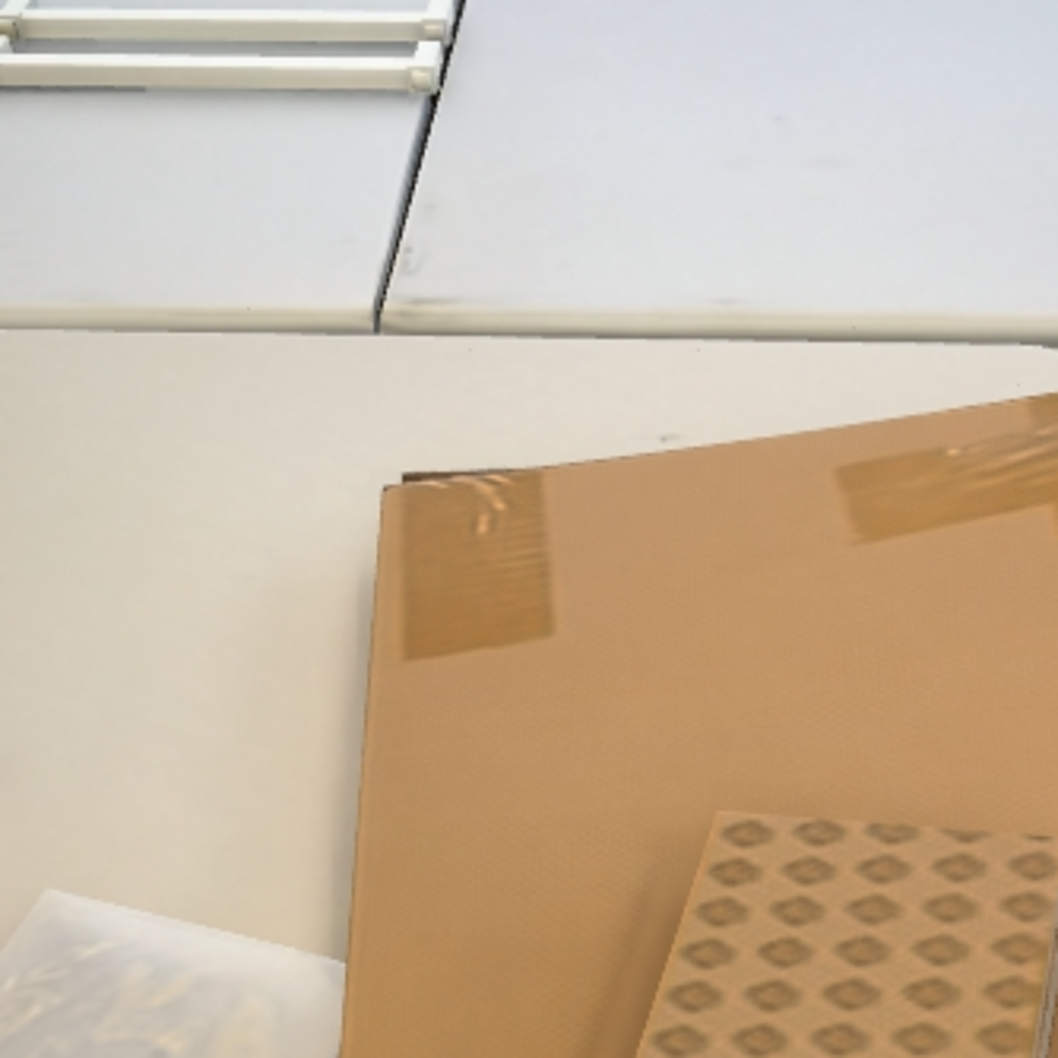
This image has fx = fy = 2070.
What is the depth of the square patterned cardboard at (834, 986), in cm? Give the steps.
Actual size ~ 10.0 cm
Edges: (665, 967), (1045, 1010)
Size in the image = sqrt((1045 - 665)**2 + (1010 - 967)**2) = 382 px
Distance from the camera = focal length * actual size / size in the image = 2070 * 10.0 / 382 = 54.2 cm
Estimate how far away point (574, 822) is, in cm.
63.7
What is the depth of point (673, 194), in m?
1.032
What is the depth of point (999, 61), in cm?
115.1
